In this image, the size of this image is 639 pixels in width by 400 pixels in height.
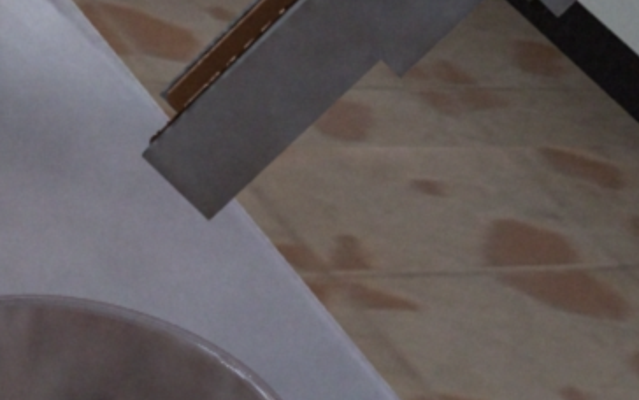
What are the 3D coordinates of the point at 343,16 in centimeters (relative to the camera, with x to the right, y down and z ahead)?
(0.4, -2.9, 42.0)

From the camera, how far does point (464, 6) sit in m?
0.418

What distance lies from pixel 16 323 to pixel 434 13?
0.311ft

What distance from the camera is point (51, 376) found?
463 millimetres

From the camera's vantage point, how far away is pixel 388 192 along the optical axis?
2415mm

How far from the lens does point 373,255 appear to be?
230.1cm

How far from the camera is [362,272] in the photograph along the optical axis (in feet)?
7.440

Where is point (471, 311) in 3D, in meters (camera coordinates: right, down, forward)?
(0.130, 0.096, 2.264)

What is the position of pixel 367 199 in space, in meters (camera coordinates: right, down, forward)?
(0.044, -0.001, 2.391)

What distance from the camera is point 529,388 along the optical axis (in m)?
2.178

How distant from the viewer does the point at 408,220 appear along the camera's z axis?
2.378 m

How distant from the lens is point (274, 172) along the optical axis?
2.383 m

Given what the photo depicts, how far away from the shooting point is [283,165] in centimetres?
240.0
